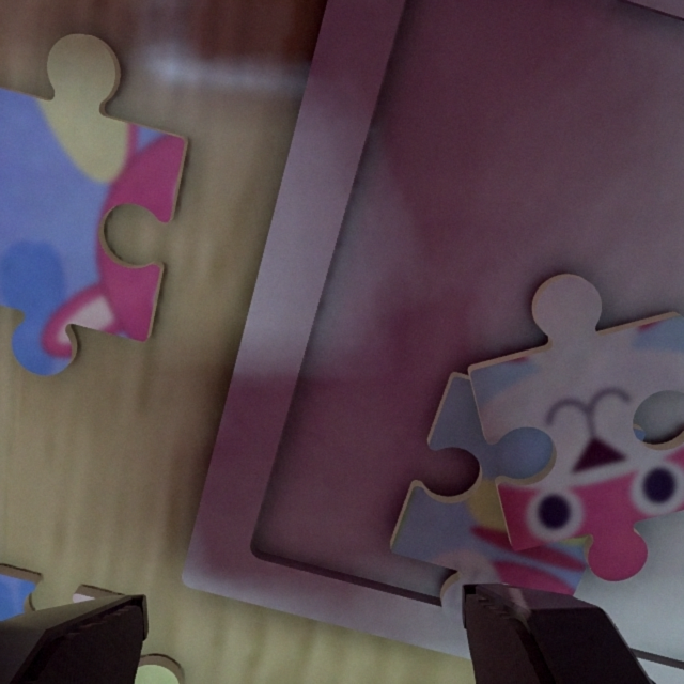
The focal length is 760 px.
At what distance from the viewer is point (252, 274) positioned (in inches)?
4.41

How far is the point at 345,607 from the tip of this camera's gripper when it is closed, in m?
0.028

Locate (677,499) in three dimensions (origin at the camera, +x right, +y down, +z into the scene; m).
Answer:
(0.050, 0.023, 0.114)

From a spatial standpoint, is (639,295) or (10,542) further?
(10,542)

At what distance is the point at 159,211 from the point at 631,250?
6.6cm

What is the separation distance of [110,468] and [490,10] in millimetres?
88

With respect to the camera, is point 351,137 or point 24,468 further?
point 24,468

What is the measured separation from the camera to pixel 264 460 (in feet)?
0.382

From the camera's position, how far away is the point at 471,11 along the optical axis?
0.097m

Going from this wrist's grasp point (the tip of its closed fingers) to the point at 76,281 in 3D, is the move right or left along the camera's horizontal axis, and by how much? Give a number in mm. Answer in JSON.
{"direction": "left", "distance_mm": 34}

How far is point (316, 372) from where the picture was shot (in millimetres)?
114

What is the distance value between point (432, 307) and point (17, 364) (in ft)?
0.211

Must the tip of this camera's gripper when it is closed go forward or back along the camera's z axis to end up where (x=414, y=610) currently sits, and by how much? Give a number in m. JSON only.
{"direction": "forward", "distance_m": 0.026}

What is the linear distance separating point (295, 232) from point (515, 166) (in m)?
0.031

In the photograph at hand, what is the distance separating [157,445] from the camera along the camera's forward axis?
4.80 inches

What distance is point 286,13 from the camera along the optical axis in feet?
0.329

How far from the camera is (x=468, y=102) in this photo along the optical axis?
0.329 feet

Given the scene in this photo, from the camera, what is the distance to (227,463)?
117 millimetres

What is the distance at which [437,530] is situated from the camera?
0.118 meters

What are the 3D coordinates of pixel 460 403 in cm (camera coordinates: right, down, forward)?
(1.7, 0.9, 11.2)

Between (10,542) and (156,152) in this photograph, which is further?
(10,542)

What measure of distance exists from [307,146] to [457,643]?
8.3cm

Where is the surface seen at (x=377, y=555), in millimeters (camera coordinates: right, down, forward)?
(6, 35, 124)

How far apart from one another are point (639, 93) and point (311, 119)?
4.3 cm

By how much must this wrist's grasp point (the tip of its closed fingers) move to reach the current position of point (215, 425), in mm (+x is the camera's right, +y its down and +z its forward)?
(-16, -22, 22)
